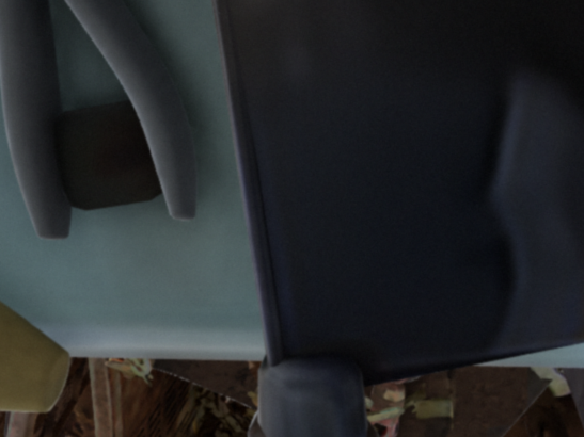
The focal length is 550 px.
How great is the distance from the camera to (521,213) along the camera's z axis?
3.46 inches

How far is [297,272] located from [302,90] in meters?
0.030

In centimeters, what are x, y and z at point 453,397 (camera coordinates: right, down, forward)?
(14.3, 15.9, 47.1)

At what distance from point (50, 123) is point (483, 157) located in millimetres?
127

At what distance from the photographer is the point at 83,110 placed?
0.540ft

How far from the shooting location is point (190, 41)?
0.542ft

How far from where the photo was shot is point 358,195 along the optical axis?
8.7 centimetres

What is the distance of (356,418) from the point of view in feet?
0.318

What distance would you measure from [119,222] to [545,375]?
398mm

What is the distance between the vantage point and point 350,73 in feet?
0.261

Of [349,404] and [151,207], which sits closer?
[349,404]

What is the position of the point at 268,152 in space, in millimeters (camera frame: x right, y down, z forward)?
(-3, -10, 85)

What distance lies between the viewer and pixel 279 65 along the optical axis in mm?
79

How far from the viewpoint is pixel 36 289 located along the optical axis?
0.683 feet

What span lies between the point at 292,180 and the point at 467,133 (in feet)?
0.092

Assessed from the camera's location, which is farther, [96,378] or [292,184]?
[96,378]
